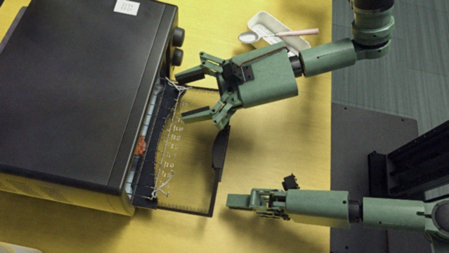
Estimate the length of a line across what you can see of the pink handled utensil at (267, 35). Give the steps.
Actual size ≈ 19.2 cm
Opposite edges: (238, 37), (317, 34)
Apparent size = √((317 − 238)² + (37 − 34)²) = 79 px
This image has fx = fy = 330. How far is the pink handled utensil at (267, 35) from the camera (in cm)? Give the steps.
Distance = focal length × actual size ÷ apparent size = 330 × 19.2 ÷ 79 = 80.2 cm
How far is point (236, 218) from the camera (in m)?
0.638
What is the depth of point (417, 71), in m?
1.846
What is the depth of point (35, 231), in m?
0.581
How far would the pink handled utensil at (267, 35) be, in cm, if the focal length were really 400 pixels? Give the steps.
Distance = focal length × actual size ÷ apparent size = 400 × 19.2 ÷ 79 = 97.2 cm
